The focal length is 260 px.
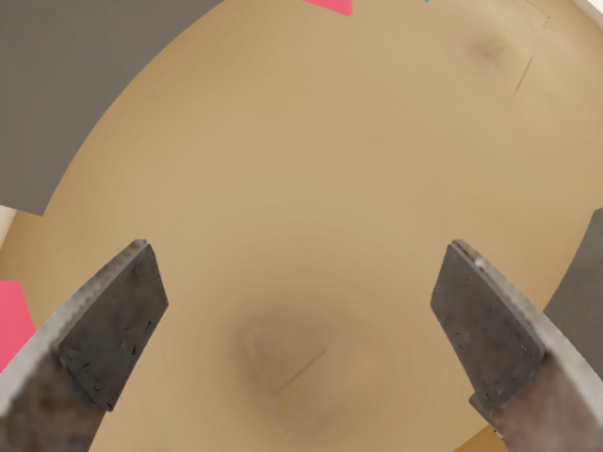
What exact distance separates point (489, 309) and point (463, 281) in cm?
1.3

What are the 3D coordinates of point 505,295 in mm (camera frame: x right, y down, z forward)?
(45, 15, 44)

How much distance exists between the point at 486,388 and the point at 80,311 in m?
0.092

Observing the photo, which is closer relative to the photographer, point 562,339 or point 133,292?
point 562,339

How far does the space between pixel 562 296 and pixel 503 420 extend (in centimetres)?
53.7

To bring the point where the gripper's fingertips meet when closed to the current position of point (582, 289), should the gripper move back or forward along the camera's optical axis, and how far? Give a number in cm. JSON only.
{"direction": "forward", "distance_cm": 18.7}

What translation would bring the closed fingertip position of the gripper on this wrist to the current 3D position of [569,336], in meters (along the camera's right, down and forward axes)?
(0.426, 0.160, 0.155)

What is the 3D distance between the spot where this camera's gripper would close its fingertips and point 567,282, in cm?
58.7

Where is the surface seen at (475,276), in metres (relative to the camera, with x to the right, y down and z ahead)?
(0.043, 0.012, 0.054)

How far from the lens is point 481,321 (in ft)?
0.160

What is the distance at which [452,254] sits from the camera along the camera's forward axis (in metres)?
0.065

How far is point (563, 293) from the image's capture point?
308 mm

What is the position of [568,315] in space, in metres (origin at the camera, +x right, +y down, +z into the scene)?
(0.459, 0.155, 0.259)

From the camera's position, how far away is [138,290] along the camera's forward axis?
6.0 cm

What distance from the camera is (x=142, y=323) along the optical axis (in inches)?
2.38

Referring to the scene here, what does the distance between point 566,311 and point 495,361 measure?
498mm

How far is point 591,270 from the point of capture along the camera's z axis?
0.860 ft

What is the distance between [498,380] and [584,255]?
59.9cm

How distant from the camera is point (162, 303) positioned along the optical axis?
0.240 ft

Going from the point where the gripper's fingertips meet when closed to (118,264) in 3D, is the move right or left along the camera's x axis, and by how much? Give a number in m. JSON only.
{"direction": "left", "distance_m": 0.046}

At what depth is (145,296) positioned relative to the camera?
0.063m

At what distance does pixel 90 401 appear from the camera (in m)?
0.035

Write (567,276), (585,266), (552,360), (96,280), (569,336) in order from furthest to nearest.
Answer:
(567,276), (585,266), (569,336), (96,280), (552,360)

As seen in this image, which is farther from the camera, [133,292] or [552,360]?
[133,292]

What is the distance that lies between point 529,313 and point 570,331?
1.502 feet

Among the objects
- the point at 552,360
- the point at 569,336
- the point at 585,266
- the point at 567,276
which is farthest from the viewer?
the point at 567,276
